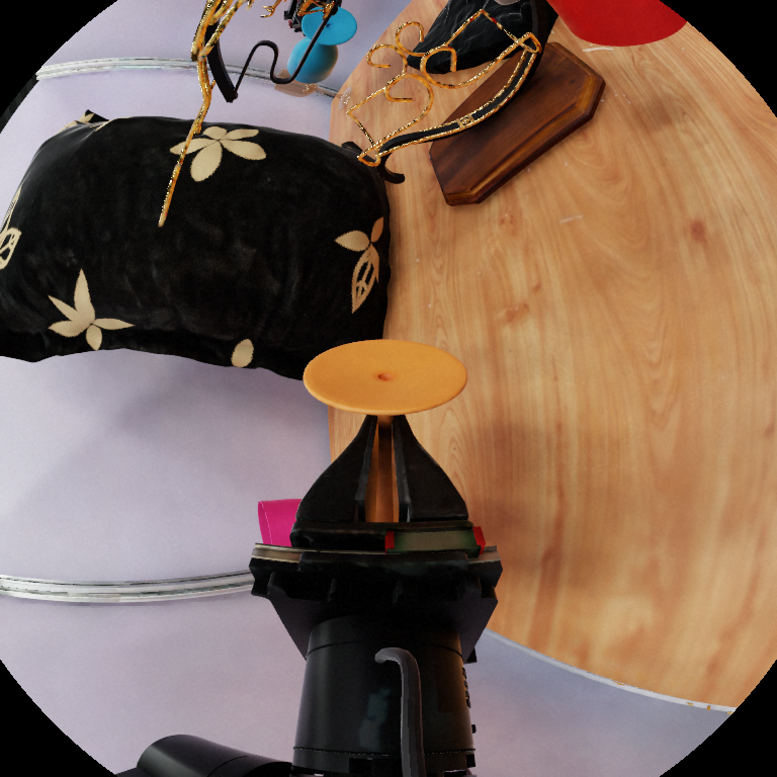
What direction, left or right, puts the gripper in line with the wine glass rack at (x=536, y=94)?
right
In gripper-forward terms, how far away is the wine glass rack at (x=536, y=94) from the tips?
12.7 cm
Seen from my wrist camera, is the wine glass rack at (x=536, y=94) above or below my line, and how far?
up by 26.0 cm
